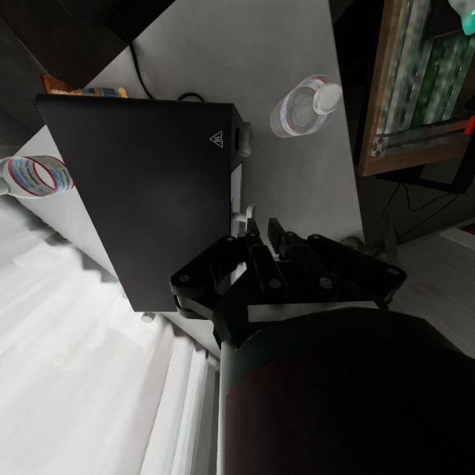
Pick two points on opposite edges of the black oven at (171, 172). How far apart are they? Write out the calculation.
Real span ≈ 24.7 cm
Edge pixels: (87, 212), (252, 135)
Apparent span = √((252 − 87)² + (212 − 135)²) = 182 px
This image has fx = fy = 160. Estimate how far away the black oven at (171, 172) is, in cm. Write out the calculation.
Depth = focal length × real span ÷ apparent span = 160 × 24.7 ÷ 182 = 21.7 cm
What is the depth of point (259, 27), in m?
0.274
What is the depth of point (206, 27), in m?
0.272
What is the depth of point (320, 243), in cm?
11.7
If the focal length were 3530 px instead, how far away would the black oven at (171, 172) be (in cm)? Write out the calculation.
Depth = focal length × real span ÷ apparent span = 3530 × 24.7 ÷ 182 = 479.1 cm
